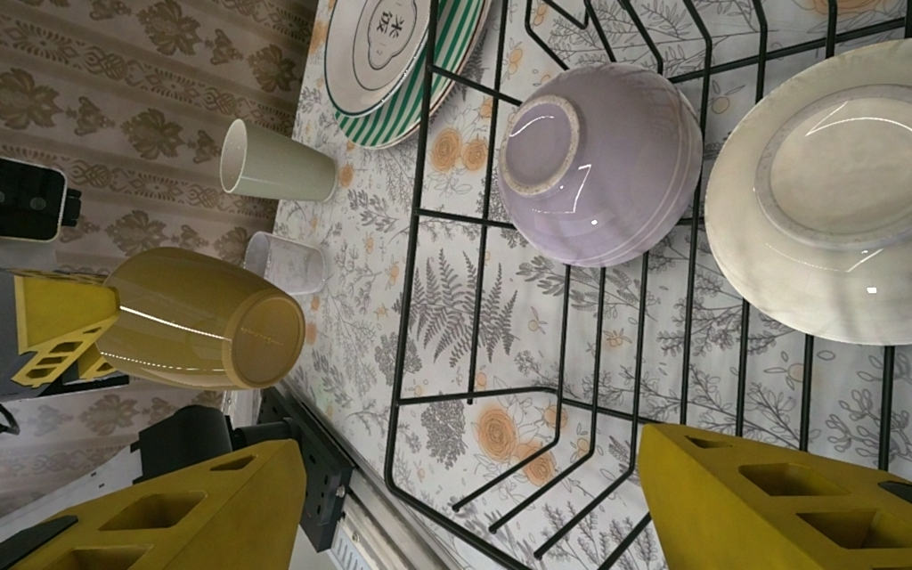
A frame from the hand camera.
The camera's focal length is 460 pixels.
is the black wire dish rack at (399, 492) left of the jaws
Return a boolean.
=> true
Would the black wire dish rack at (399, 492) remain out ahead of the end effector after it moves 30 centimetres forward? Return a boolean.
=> false
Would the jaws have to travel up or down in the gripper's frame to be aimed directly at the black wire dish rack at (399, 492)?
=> down
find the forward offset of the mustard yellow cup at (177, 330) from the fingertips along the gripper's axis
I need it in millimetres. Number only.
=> 109
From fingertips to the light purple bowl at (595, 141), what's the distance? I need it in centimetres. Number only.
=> 17.2
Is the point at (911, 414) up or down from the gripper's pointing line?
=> down
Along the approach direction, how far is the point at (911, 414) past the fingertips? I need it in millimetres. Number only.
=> 82
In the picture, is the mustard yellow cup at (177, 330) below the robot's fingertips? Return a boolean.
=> false
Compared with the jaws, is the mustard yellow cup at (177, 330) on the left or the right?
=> left
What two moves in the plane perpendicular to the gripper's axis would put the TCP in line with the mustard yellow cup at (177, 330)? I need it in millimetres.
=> 129 to the left and 37 down
